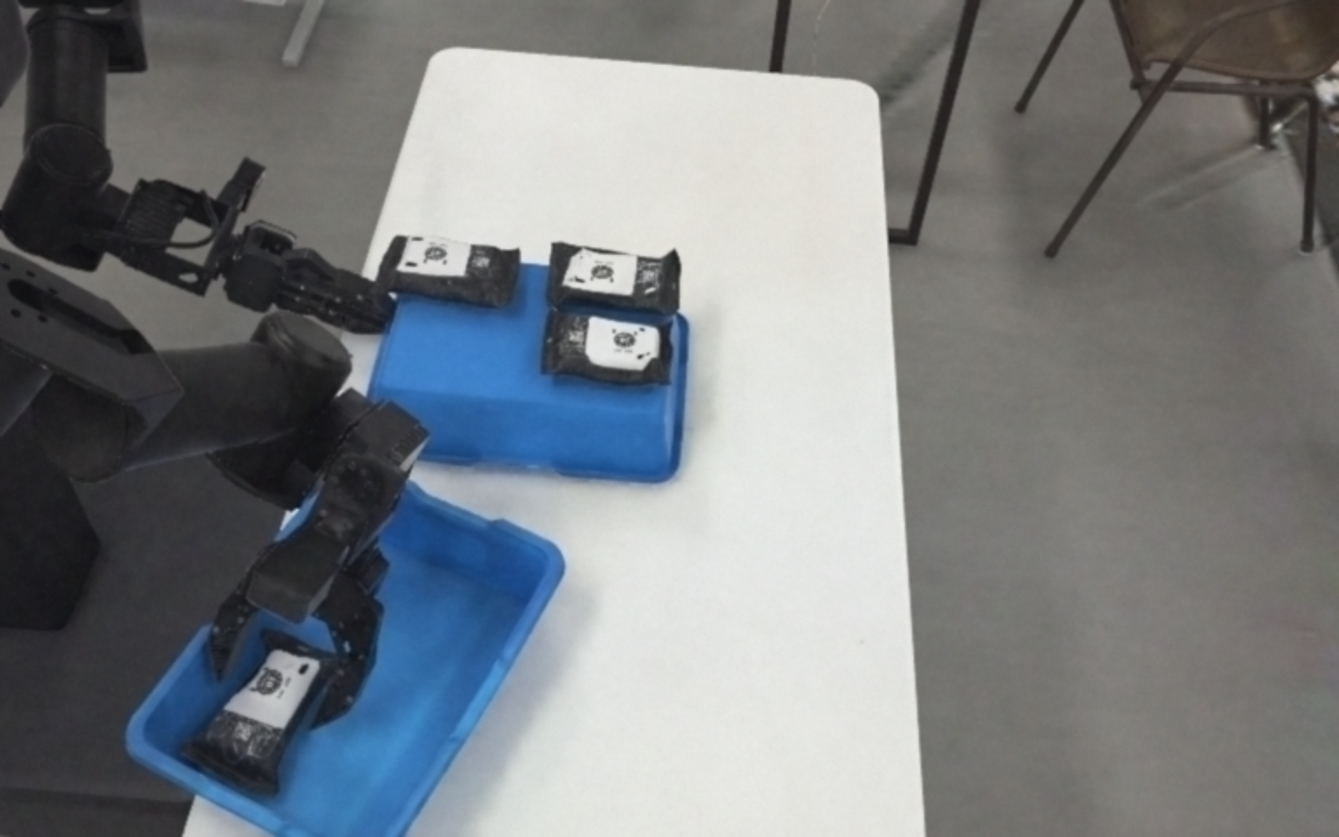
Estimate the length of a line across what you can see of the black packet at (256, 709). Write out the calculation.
True size ≈ 13.4 cm
Edge pixels: (224, 777), (292, 634)
Apparent size = sqrt((292 - 224)^2 + (777 - 634)^2) = 158 px
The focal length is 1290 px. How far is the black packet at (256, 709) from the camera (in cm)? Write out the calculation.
Depth = focal length * true size / apparent size = 1290 * 13.4 / 158 = 109.4 cm
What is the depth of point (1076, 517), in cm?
221.8
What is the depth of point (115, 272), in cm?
248.5
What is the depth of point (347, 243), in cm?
256.8
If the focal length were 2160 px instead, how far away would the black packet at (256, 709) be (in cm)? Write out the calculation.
Depth = focal length * true size / apparent size = 2160 * 13.4 / 158 = 183.2 cm
